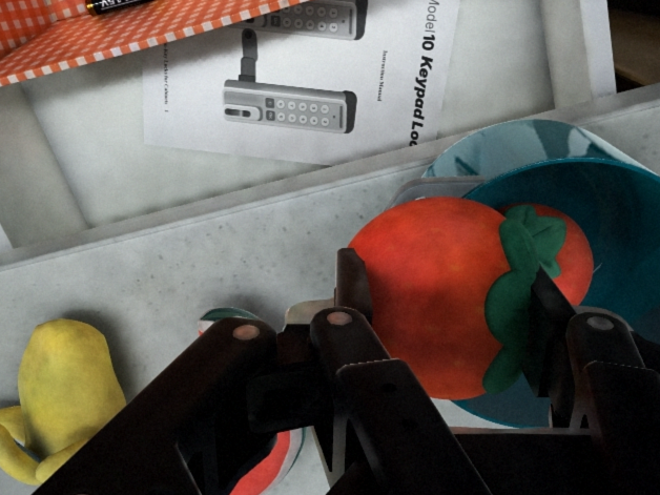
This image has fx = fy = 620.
does point (530, 423) sit closer to the lens than point (275, 81) does
True or false? Answer: true
quick q: point (106, 167) farther from cam than point (240, 233)? True or false? Answer: true
How far is point (233, 156) from where the picture was taken (millimeters)? Answer: 467 mm
